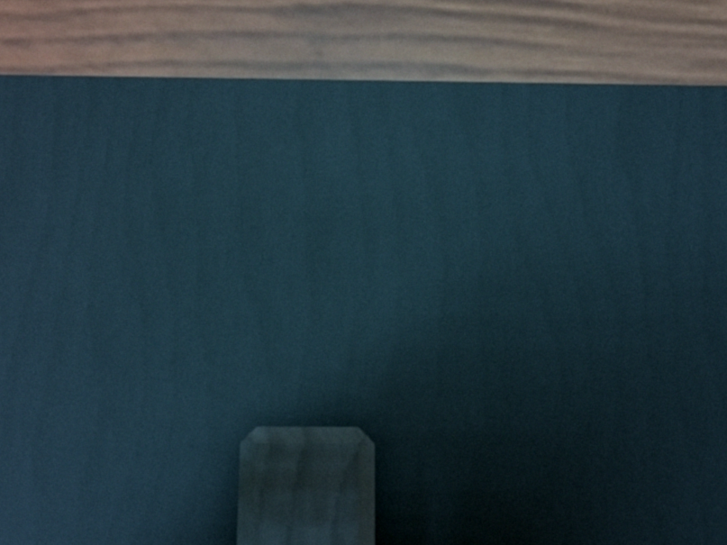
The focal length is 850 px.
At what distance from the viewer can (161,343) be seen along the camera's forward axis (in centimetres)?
10.2

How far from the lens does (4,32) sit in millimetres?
304

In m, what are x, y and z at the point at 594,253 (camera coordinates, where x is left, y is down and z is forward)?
(-0.029, -0.002, 0.107)

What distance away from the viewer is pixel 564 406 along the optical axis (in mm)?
102

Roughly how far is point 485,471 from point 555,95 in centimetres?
4.9

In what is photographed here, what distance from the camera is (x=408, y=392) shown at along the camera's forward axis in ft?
0.334

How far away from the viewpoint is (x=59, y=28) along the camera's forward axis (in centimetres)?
30.5

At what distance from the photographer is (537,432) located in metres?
0.101

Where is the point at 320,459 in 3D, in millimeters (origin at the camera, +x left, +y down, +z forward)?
(4, 16, 74)

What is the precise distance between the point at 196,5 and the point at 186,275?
231 millimetres

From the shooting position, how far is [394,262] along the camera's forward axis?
10.5 centimetres

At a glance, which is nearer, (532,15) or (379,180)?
(379,180)

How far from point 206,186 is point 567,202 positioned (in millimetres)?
46

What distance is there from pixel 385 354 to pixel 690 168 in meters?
0.046

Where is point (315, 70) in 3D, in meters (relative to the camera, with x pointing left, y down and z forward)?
(0.017, -0.073, 0.306)

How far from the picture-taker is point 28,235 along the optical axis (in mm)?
104

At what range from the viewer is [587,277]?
0.348 ft

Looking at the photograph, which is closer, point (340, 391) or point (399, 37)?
point (340, 391)

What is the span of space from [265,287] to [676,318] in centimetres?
5.1

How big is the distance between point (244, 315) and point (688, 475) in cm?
5.6
